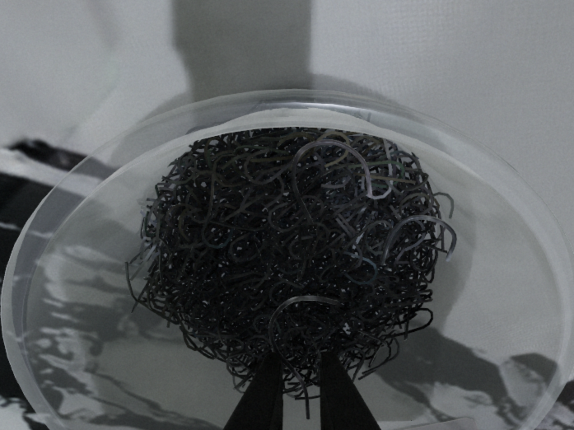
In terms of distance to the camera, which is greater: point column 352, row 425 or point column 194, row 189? point column 194, row 189
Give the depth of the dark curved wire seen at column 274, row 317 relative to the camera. 97 mm
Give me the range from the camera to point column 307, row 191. 94 mm
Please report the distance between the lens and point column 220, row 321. 117 mm
